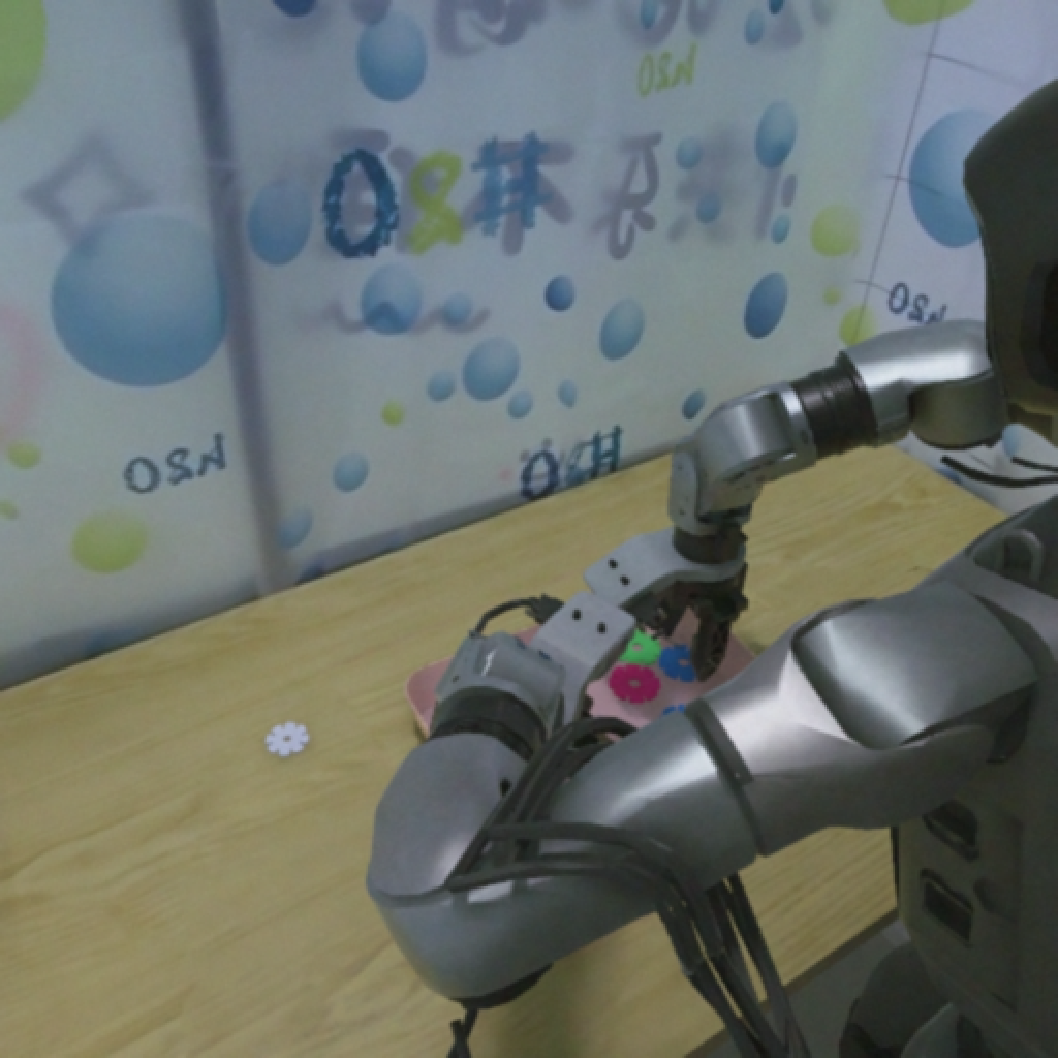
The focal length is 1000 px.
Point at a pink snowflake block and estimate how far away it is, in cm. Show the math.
Position in the image: (620, 678)
Edges: (610, 682), (660, 682)
Size in the image = 660 − 610 = 50 px
Actual size ≈ 4.1 cm
Distance from the camera = focal length × actual size ÷ size in the image = 1000 × 4.1 ÷ 50 = 82.0 cm
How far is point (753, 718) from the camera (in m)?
0.384
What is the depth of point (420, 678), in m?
0.766
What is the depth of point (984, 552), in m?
0.433
